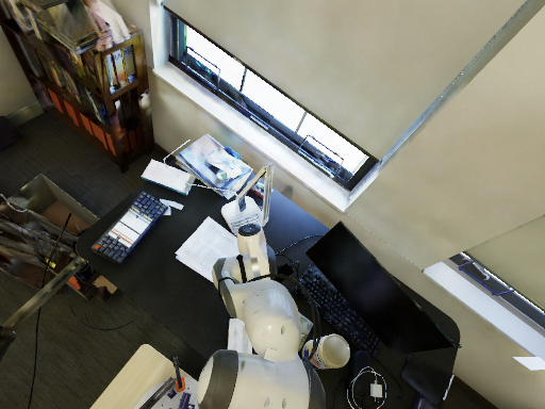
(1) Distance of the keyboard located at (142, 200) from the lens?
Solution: 1.33 m.
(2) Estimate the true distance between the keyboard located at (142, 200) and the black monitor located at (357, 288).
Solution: 0.95 m.
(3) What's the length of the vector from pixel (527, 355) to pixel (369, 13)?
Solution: 1.70 m.
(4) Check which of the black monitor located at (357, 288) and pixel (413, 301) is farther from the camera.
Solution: The black monitor located at (357, 288).
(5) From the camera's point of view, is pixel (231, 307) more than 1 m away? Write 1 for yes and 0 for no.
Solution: 0
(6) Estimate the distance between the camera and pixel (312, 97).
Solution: 1.32 m.
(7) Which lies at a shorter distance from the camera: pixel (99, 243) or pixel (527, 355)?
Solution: Pixel (99, 243).
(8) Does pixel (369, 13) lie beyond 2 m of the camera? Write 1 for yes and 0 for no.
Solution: 0
